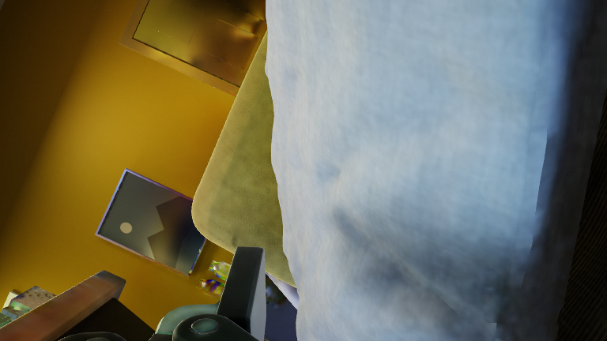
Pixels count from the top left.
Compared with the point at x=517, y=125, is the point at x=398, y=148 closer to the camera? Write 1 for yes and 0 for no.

0

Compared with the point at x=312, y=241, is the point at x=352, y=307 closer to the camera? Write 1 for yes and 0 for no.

1

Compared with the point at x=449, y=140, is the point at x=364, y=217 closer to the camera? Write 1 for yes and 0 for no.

0

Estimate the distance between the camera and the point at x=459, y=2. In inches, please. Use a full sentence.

The camera's distance to the point at x=459, y=2 comes out to 4.2 inches.

